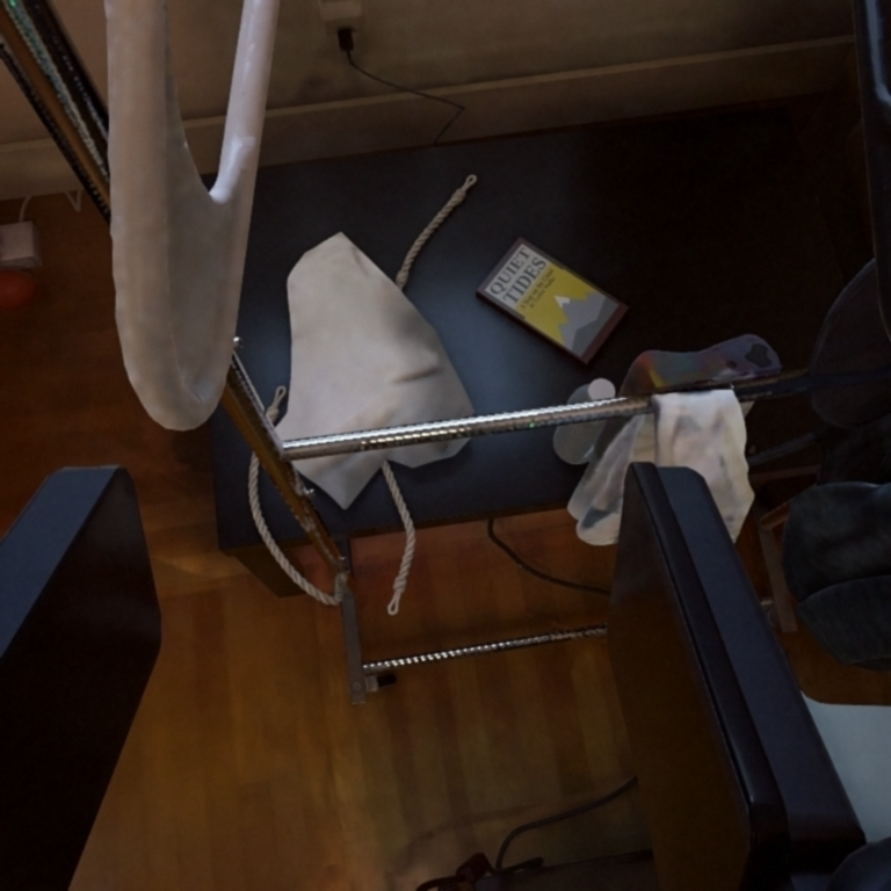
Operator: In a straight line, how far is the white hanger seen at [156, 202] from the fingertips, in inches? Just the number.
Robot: 2.3
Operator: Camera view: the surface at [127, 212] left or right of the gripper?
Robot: left
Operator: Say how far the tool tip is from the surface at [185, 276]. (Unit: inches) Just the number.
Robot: 2.7
